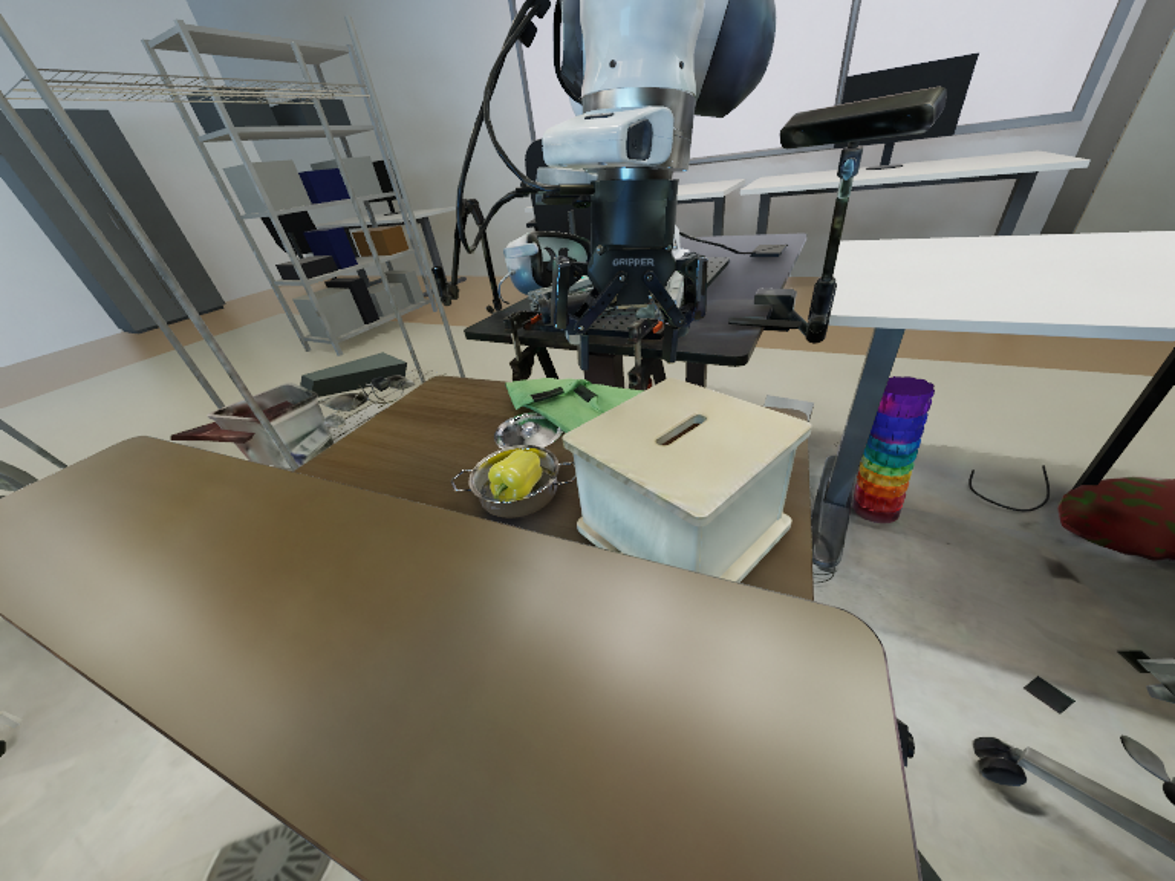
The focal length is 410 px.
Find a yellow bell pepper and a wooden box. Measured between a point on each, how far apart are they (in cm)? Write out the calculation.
Yellow bell pepper: at (524, 470), depth ≈ 44.2 cm
Wooden box: at (706, 485), depth ≈ 28.5 cm
Difference in the image plane ≈ 15.0 cm
Depth difference = 44.2 - 28.5 = 15.7 cm
Total distance = sqrt(difference in the image plane^2 + depth difference^2) = sqrt(15.0^2 + 15.7^2) = 21.7 cm
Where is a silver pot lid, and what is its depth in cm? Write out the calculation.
Position in the image: (536, 422)
Edge pixels: (496, 430), (559, 428)
Apparent span = sqrt((559 - 496)^2 + (430 - 428)^2) = 63 px
Physical span ≈ 9.1 cm
Depth = focal length * physical span / apparent span = 410 * 9.1 / 63 = 59.2 cm
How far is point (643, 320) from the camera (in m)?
0.702
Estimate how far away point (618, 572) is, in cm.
21.6
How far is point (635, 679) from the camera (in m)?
0.172
